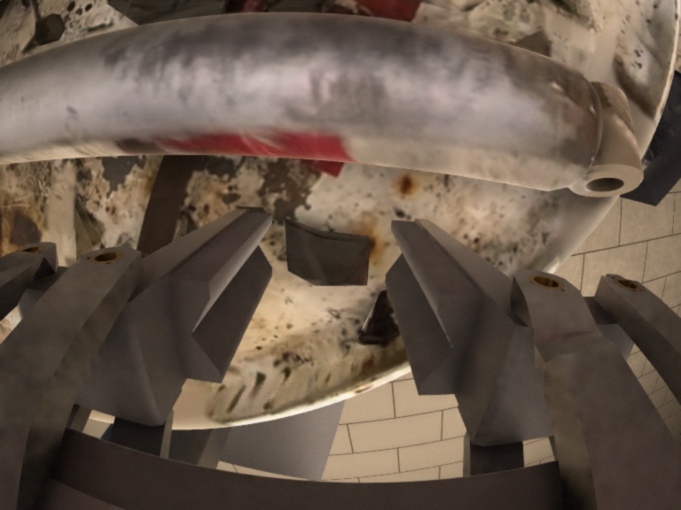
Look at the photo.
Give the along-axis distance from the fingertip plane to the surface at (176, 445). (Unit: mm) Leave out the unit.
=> 158
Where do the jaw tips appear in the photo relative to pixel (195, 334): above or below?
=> above
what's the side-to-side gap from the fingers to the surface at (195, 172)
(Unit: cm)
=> left: 4.6
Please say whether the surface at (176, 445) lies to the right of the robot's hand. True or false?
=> false
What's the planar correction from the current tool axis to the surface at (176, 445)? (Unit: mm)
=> left: 208, down: 312
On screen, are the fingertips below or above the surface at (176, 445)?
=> above
